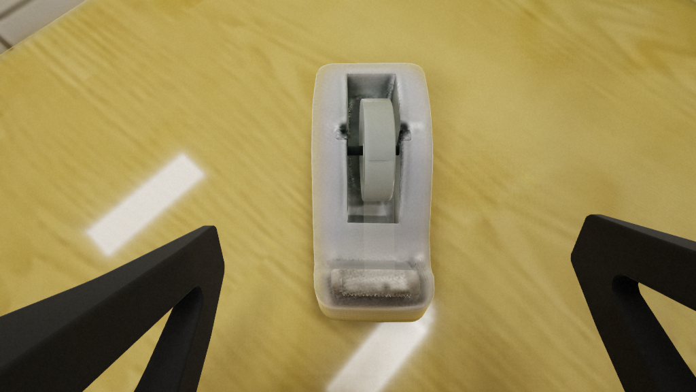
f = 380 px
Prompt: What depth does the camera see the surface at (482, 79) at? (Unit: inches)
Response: roughly 9 inches

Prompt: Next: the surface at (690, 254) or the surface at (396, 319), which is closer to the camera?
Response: the surface at (690, 254)

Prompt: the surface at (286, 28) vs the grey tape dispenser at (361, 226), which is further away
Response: the surface at (286, 28)

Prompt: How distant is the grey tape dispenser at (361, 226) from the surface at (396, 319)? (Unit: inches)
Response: roughly 2 inches

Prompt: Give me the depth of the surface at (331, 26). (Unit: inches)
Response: roughly 10 inches

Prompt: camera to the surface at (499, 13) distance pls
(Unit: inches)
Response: roughly 10 inches

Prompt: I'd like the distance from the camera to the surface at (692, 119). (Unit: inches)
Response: roughly 9 inches

